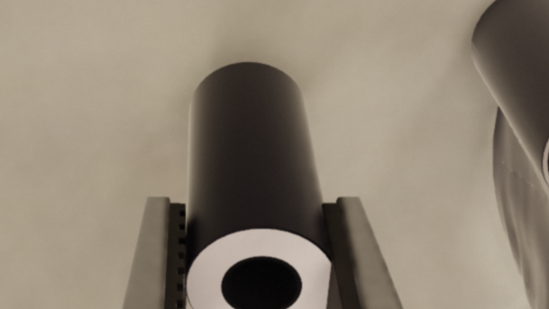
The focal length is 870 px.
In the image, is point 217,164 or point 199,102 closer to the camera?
point 217,164

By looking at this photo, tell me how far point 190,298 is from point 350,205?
1.36 inches

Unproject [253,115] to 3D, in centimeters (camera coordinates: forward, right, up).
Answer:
(17.9, -0.4, 0.8)

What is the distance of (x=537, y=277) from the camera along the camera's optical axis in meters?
0.21

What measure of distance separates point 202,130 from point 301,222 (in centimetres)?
3.9

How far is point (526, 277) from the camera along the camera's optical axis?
22.5 centimetres

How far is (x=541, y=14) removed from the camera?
198mm

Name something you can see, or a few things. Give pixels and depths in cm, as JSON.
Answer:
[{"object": "black roll", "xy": [262, 201], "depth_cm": 15.5}]

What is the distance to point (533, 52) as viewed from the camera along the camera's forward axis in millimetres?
189

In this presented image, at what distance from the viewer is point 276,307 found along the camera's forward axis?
0.525 feet

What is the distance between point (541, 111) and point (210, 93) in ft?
0.22

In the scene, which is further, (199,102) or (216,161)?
(199,102)

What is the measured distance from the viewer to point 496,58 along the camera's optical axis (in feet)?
0.66

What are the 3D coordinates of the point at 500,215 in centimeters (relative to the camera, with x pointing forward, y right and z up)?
(24.0, 6.1, -1.7)

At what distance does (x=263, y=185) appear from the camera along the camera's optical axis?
0.523 ft

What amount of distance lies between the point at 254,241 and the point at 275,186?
1.3 centimetres

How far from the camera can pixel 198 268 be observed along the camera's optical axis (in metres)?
0.15
